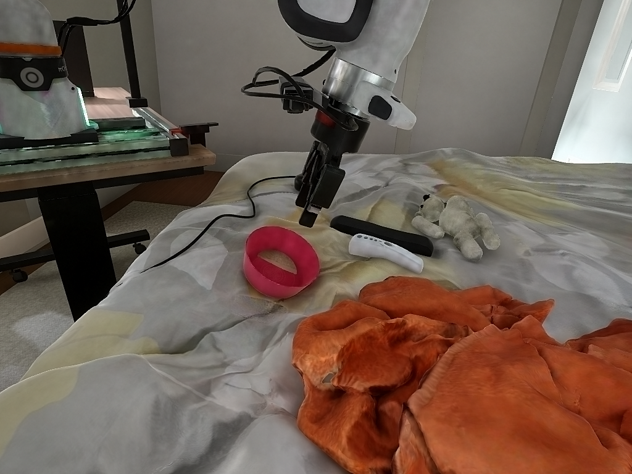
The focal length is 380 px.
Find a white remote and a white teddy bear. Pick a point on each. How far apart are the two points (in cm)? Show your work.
White remote: pixel (401, 258), depth ~ 64.7 cm
White teddy bear: pixel (451, 220), depth ~ 79.1 cm
Difference across the image ~ 15.4 cm
Depth difference = 79.1 - 64.7 = 14.4 cm
Straight-line distance = sqrt(difference across the image**2 + depth difference**2) = sqrt(15.4**2 + 14.4**2) = 21.1 cm
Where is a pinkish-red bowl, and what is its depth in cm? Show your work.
Pixel: (267, 277)
Edges: (244, 258), (319, 267)
Size in pixels = sqrt((319 - 244)**2 + (267 - 258)**2) = 76 px
True size ~ 11.8 cm
Distance = focal length * true size / size in pixels = 380 * 11.8 / 76 = 59.0 cm
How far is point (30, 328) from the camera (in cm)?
143.7
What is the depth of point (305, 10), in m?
0.44
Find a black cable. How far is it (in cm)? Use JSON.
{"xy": [191, 244], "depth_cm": 62.3}
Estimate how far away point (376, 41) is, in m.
0.46
